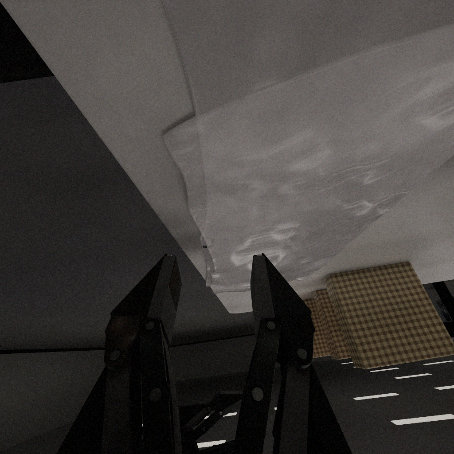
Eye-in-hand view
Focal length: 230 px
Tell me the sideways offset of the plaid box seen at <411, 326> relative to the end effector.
Right: 21 cm.

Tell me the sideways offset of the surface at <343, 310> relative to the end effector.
Right: 14 cm.

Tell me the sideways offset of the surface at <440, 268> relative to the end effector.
Right: 34 cm.

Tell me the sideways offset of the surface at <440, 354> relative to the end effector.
Right: 23 cm.

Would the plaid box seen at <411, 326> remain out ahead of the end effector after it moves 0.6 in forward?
Yep.

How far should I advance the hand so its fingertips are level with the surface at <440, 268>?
15 cm.

